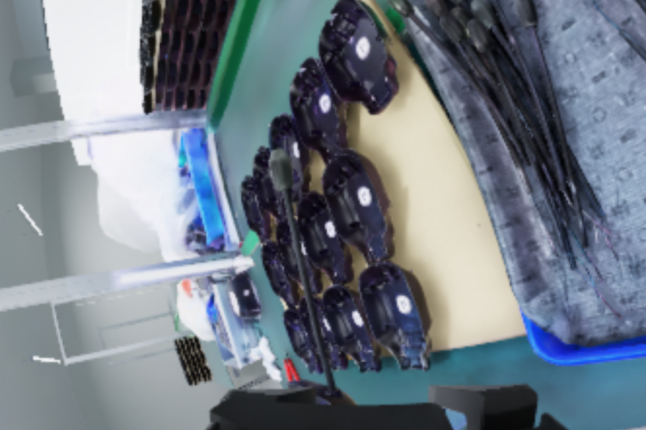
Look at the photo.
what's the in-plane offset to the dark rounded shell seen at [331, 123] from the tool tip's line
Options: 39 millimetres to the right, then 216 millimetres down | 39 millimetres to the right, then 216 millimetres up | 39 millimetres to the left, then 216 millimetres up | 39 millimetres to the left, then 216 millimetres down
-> 39 millimetres to the left, then 216 millimetres up
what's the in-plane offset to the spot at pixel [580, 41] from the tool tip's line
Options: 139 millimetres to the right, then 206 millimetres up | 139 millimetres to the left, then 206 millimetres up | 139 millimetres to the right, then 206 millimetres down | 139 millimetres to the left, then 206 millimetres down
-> 139 millimetres to the right, then 206 millimetres up
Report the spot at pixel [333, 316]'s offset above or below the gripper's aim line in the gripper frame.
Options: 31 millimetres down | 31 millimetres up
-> 31 millimetres down
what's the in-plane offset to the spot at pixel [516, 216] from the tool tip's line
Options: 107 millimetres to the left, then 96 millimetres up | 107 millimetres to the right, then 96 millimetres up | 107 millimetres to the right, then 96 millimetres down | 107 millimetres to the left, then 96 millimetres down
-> 107 millimetres to the right, then 96 millimetres up
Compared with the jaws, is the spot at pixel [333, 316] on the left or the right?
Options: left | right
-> left
